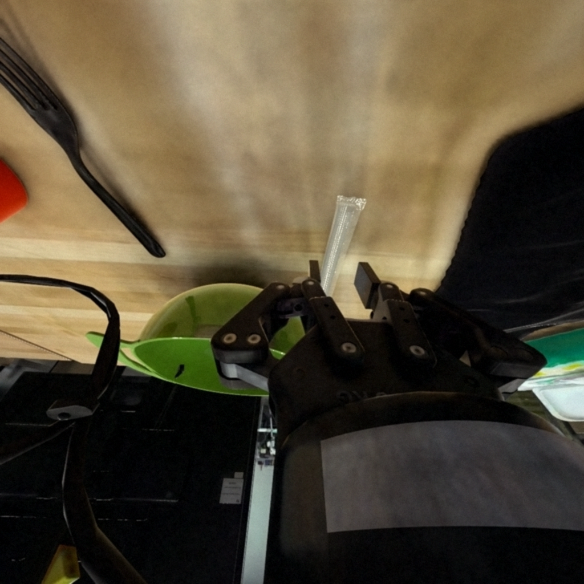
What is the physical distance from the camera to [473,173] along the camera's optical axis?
13.0 cm

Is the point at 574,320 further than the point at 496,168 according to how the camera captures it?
Yes

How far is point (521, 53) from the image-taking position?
0.091 meters

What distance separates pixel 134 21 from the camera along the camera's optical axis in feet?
0.293

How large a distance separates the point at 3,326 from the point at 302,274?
563 mm

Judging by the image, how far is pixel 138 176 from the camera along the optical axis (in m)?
0.142

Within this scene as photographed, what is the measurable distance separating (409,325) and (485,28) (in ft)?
0.434

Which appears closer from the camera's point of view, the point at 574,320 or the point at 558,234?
the point at 558,234

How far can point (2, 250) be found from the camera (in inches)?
8.18

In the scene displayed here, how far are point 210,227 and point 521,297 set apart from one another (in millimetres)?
291

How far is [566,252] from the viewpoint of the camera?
0.486ft

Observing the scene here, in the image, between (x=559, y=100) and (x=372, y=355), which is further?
(x=559, y=100)

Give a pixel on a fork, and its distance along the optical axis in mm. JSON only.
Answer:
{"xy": [52, 120], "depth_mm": 116}

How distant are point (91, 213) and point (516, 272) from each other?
0.362 m

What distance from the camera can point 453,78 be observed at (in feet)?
0.321

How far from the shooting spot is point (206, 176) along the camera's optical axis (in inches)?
5.50

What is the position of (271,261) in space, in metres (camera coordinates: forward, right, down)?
(0.201, -0.020, -0.031)

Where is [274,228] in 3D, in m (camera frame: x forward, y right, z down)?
(0.171, -0.015, -0.054)

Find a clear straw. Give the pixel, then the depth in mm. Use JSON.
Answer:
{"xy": [347, 223], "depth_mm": 149}
